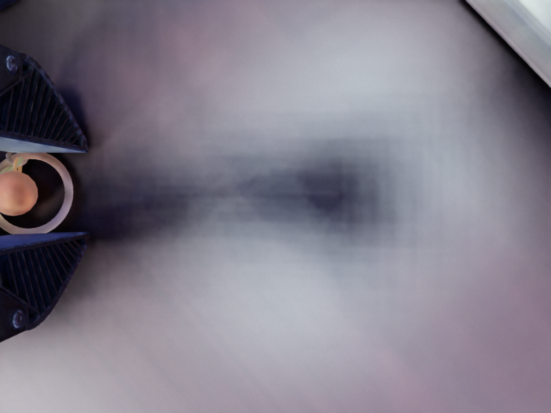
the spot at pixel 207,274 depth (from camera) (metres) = 0.189
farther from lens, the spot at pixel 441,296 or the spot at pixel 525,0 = spot at pixel 441,296
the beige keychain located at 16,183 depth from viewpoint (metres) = 0.180
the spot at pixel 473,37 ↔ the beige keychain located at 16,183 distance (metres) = 0.162
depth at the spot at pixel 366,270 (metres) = 0.184
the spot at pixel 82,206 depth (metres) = 0.192
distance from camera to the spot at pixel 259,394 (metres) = 0.188
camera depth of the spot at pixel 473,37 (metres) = 0.179
